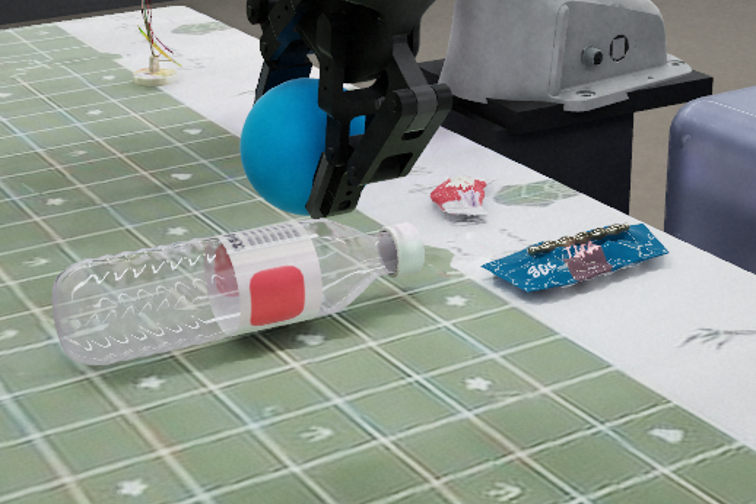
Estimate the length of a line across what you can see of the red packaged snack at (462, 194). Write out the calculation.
Physical size ≈ 3.8 cm
Endpoints: (430, 192), (484, 197)
Size in pixels = √((484 - 430)² + (197 - 192)²) = 54 px
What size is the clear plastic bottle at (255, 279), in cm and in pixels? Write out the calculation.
Physical size ≈ 20.5 cm
Endpoints: (54, 320), (396, 251)
Size in pixels = √((396 - 54)² + (320 - 251)²) = 349 px
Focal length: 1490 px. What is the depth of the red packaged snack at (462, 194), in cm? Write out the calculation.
Depth = focal length · physical size / size in pixels = 1490 · 3.8 / 54 = 104.9 cm
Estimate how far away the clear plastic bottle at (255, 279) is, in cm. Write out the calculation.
Depth = focal length · physical size / size in pixels = 1490 · 20.5 / 349 = 87.5 cm
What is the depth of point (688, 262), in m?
0.949
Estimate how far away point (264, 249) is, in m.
0.839
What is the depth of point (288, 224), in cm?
86.3
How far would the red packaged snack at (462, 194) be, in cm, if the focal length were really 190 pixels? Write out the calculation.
Depth = focal length · physical size / size in pixels = 190 · 3.8 / 54 = 13.4 cm
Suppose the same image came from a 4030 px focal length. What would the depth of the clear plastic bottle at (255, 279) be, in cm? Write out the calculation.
Depth = focal length · physical size / size in pixels = 4030 · 20.5 / 349 = 236.7 cm
